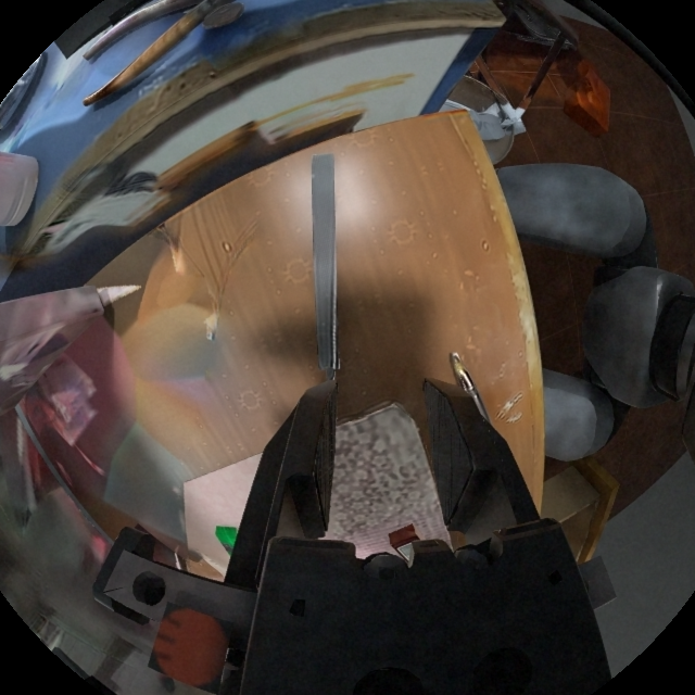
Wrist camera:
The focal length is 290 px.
What's the range from the camera to the surface at (593,512)?
A. 13.5 centimetres
B. 39.1 centimetres
C. 23.0 centimetres
D. 8.0 centimetres
Answer: C.
What is the distance between the camera and the scalpel near (328,332)?
A. 12.7 centimetres
B. 21.5 centimetres
C. 36.2 centimetres
Answer: A.
Let me check the distance from the scalpel near (328,332) to the surface at (659,291).
A. 27.2 centimetres
B. 8.1 centimetres
C. 14.8 centimetres
D. 4.4 centimetres
Answer: A.
Are the camera and the surface at (614,379) separated by more than 43 centimetres?
A. No
B. Yes
Answer: A.
What's the distance to the surface at (659,291) from the camera position?
A. 14.0 centimetres
B. 28.0 centimetres
Answer: A.
which one is more distant the surface at (326,320) or the surface at (606,204)
A. the surface at (606,204)
B. the surface at (326,320)
Answer: A.
Between the surface at (293,434) and the surface at (597,292), which is further from where the shot was taken?
A. the surface at (293,434)
B. the surface at (597,292)
Answer: B.
How far does the surface at (606,204) sit from the surface at (326,320)?
A. 27.7 centimetres
B. 13.5 centimetres
C. 56.8 centimetres
Answer: A.
